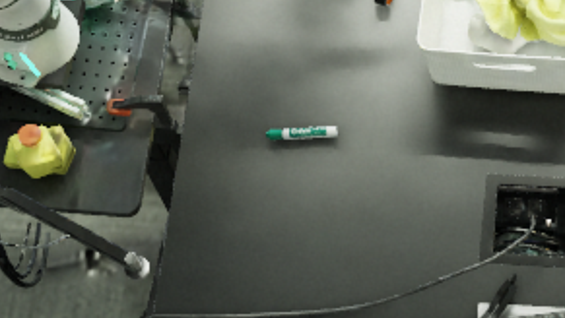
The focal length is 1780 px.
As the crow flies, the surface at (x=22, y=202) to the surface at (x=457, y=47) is 0.86 m.
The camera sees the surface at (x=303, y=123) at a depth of 3.05 m.
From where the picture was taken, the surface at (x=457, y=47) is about 3.06 m away.
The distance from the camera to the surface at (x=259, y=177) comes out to 3.02 m.
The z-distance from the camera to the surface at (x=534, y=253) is 2.92 m.
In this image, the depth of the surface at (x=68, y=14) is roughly 3.04 m.
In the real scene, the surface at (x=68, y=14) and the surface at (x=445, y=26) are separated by 0.65 m, point to point.
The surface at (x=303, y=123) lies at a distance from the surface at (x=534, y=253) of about 0.45 m.
